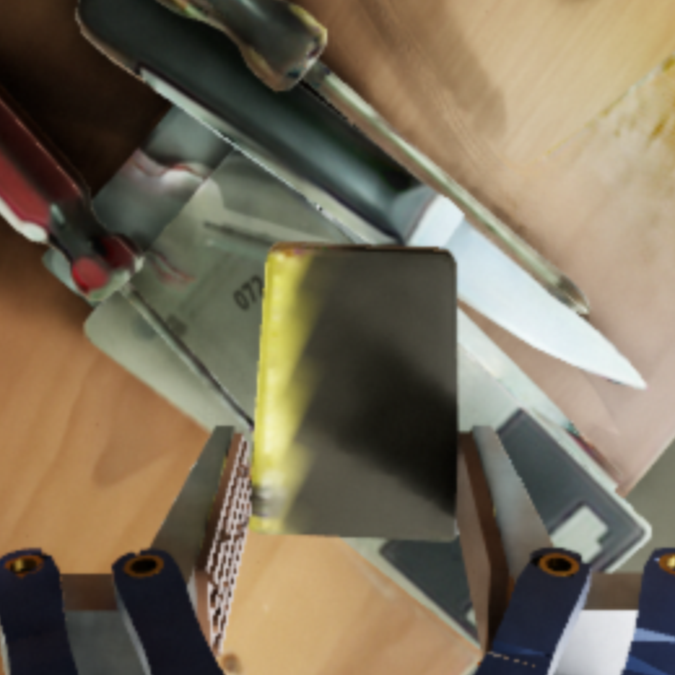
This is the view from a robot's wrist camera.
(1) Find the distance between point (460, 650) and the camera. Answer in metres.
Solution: Around 0.278 metres
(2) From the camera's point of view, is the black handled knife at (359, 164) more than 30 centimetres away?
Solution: No
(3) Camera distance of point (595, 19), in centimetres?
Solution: Around 21.9 centimetres
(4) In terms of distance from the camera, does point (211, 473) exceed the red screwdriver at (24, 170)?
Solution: No
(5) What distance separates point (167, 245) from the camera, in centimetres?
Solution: Around 23.4 centimetres
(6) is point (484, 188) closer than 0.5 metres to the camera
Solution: Yes
